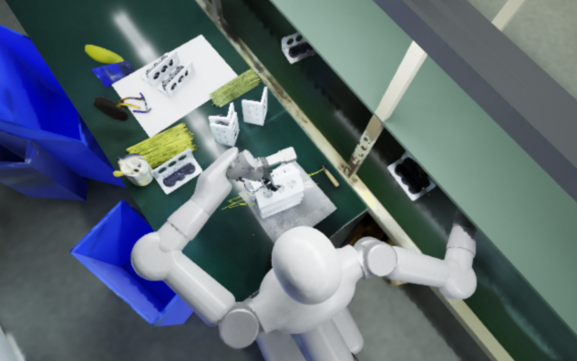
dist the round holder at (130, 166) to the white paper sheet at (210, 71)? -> Just about 2.0 ft.
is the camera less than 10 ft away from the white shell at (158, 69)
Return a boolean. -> true
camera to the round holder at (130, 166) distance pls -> Roughly 4.9 ft from the viewpoint.
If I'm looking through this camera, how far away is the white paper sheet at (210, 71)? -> It's roughly 5.9 ft from the lens.
